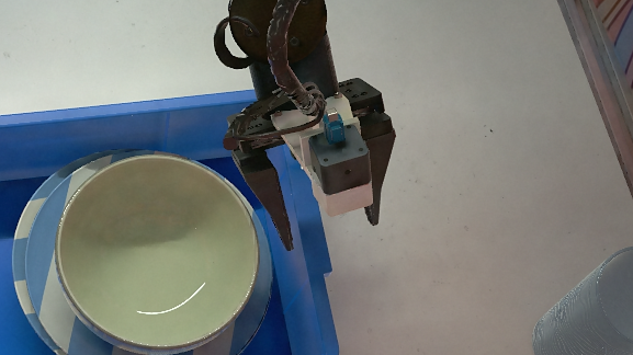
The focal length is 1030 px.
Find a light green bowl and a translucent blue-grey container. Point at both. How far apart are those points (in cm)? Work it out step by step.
Light green bowl: pixel (145, 238), depth: about 83.8 cm
Translucent blue-grey container: pixel (597, 340), depth: about 77.9 cm
Difference in the image plane: about 35.3 cm
Depth difference = 83.8 - 77.9 = 5.9 cm
Total distance = sqrt(difference in the image plane^2 + depth difference^2) = sqrt(35.3^2 + 5.9^2) = 35.8 cm
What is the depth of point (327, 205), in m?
0.640
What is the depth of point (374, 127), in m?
0.695
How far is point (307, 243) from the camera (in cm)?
80.2
